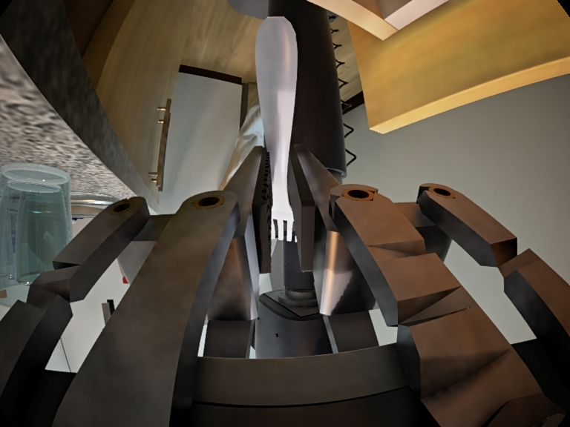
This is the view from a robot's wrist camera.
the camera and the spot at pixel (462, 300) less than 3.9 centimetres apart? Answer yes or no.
Yes
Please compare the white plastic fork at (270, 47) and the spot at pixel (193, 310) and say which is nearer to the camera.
The spot at pixel (193, 310)
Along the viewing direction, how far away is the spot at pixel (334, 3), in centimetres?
11.5 centimetres
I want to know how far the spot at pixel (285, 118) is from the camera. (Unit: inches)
3.3 inches
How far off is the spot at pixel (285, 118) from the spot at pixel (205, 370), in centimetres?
8.3 centimetres
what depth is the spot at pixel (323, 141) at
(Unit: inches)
16.7 inches
